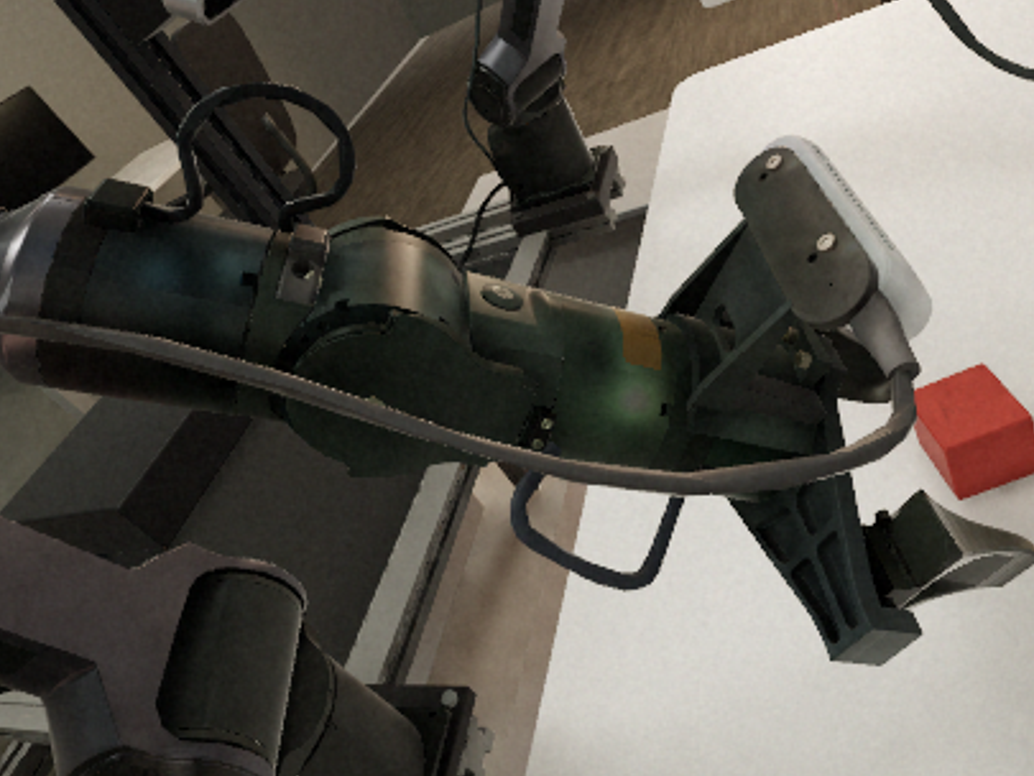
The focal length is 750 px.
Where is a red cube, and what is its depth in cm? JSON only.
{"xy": [986, 440], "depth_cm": 41.4}
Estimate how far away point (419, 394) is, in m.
0.21
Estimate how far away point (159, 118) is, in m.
0.51
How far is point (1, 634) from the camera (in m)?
0.26
